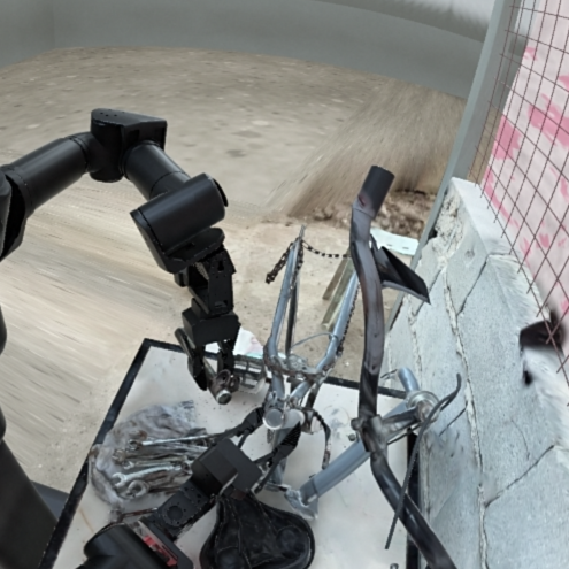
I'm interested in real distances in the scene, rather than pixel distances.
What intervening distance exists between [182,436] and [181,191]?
488mm

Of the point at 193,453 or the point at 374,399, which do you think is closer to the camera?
the point at 374,399

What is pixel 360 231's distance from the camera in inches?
18.65

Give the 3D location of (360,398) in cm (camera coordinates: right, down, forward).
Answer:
(9.5, 13.8, 52.3)

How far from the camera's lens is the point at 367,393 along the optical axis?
0.517 m

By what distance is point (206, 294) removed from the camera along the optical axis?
2.322ft

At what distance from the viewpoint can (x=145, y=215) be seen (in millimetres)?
563

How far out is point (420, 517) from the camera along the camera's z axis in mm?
421

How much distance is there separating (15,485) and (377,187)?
71.9 cm

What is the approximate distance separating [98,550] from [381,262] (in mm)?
504

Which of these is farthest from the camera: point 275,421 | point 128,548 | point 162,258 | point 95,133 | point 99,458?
point 99,458

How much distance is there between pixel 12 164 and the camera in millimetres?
528

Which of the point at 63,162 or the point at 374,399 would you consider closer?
the point at 374,399

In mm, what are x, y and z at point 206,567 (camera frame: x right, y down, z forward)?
(-116, 441, 578)

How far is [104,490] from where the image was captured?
2.235ft

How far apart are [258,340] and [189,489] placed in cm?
121.8

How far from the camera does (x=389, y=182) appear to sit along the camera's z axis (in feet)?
1.541
